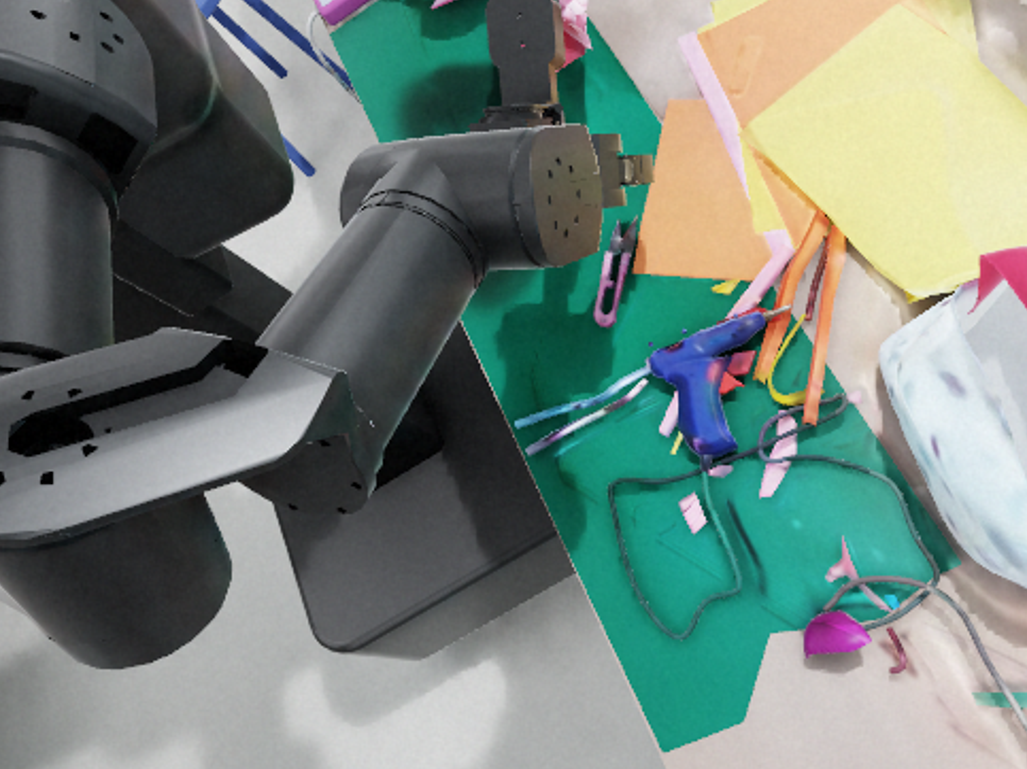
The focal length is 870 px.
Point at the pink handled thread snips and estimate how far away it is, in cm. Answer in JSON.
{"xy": [626, 251], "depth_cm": 87.8}
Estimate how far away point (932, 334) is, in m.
0.659
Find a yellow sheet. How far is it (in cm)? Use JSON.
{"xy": [902, 126], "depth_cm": 82.8}
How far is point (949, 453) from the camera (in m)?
0.642
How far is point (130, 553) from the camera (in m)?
0.313
